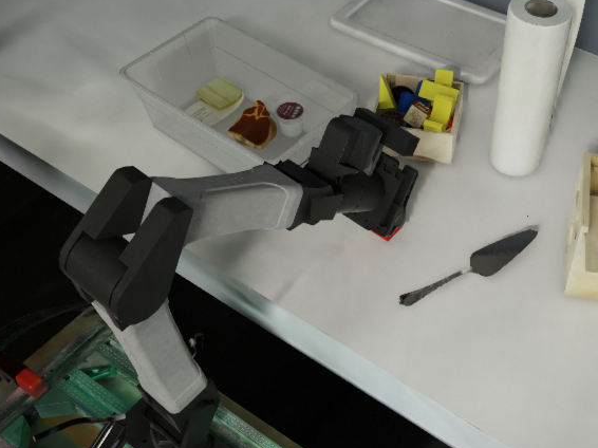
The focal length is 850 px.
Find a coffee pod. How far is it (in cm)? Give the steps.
Pixel: (290, 126)
Edge pixels: (290, 100), (290, 138)
Size in pixels = 138 - 100 = 38 px
Physical size: about 6.1 cm
Depth = focal length * physical size / size in pixels = 850 * 6.1 / 38 = 136.4 cm
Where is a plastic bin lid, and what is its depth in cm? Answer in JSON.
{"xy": [389, 13], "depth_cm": 161.8}
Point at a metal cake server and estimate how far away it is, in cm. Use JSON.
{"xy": [482, 258], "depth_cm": 121.7}
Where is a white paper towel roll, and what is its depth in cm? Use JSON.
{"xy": [544, 39], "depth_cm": 114.7}
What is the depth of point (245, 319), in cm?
243.3
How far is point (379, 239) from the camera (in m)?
1.247
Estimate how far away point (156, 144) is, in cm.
138.0
